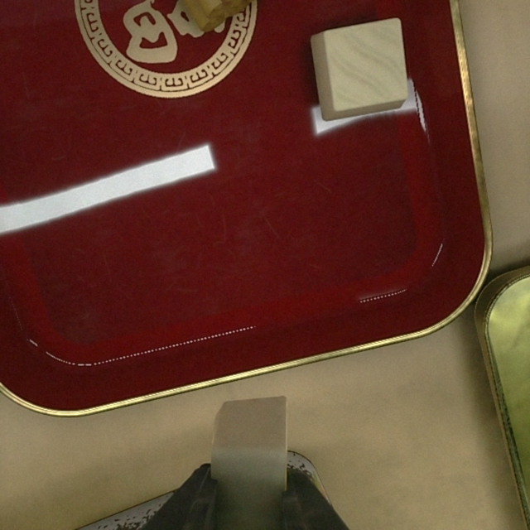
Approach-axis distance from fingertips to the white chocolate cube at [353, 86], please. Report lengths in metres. 0.092
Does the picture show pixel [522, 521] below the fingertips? yes
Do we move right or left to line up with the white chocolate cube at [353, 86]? right
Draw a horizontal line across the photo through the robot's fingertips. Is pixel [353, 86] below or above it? above
